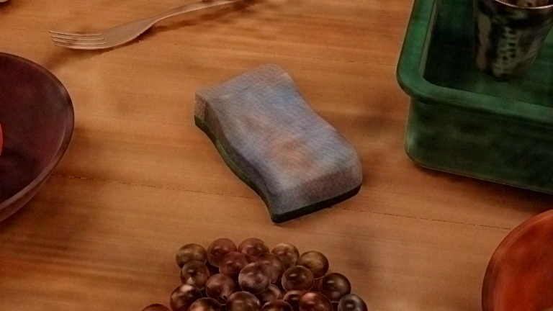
> At what distance from the camera does the fork near <97, 37> appear?
about 26.2 inches
> How wide is the blue sponge near <267, 143> where the fingers would close on it?
about 2.7 inches
> Give the depth of the dark purple grapes near <254, 294> relative to the camera.
about 18.9 inches
